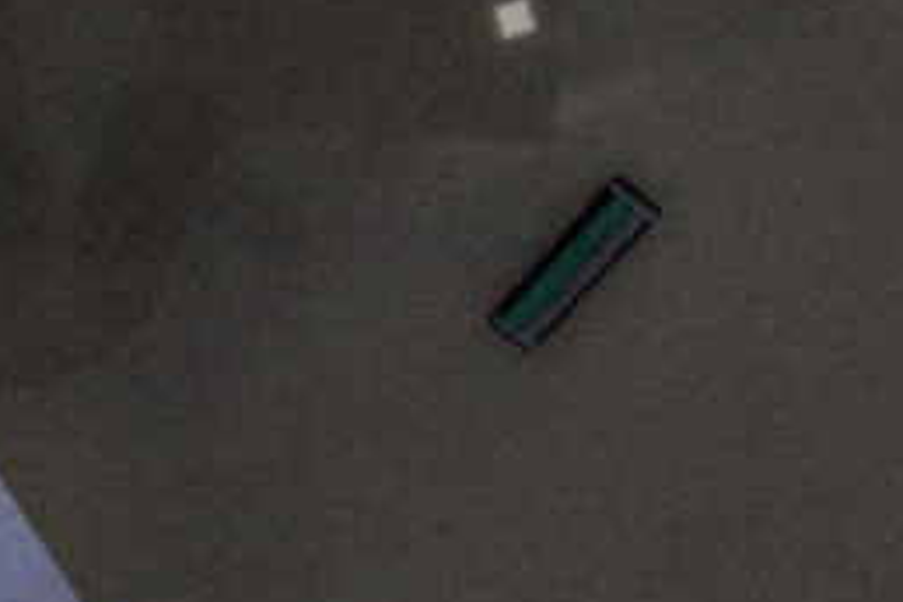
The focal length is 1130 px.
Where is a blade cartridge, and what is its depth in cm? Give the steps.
Pixel: (561, 278)
Endpoints: (509, 339), (640, 193)
Size in pixels = sqrt((640 - 509)**2 + (339 - 193)**2) = 196 px
Real size ~ 3.8 cm
Distance from the camera = focal length * real size / size in pixels = 1130 * 3.8 / 196 = 21.9 cm
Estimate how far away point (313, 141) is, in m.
0.214
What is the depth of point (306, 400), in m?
0.236
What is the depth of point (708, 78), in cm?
20.9
